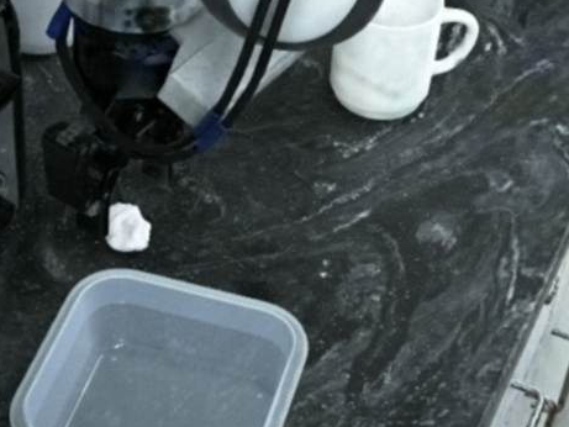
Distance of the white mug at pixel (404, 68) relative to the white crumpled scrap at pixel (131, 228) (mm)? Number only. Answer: 240
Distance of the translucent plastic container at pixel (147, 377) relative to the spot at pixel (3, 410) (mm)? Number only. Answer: 91
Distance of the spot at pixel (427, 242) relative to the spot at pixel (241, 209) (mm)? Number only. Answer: 133
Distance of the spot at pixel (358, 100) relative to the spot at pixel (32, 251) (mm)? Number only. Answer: 275
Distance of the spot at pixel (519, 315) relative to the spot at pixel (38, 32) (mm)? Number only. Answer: 427
